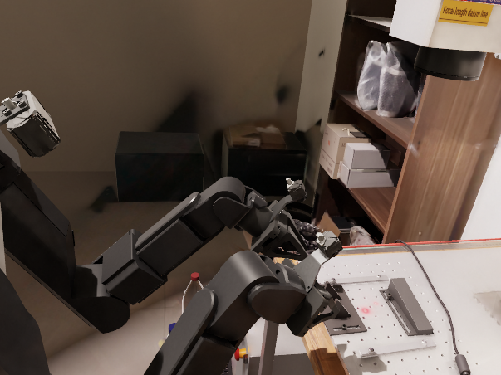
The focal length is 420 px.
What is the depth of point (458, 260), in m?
0.96
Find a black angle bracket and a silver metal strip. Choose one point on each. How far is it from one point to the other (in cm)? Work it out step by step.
Black angle bracket: at (405, 306), depth ≈ 77.6 cm
Silver metal strip: at (395, 348), depth ≈ 70.6 cm
Difference across the image ≈ 6.7 cm
Depth difference = 77.6 − 70.6 = 7.0 cm
Total distance = √(difference across the image² + depth difference²) = √(6.7² + 7.0²) = 9.7 cm
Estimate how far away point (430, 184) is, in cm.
128.7
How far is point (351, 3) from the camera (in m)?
1.56
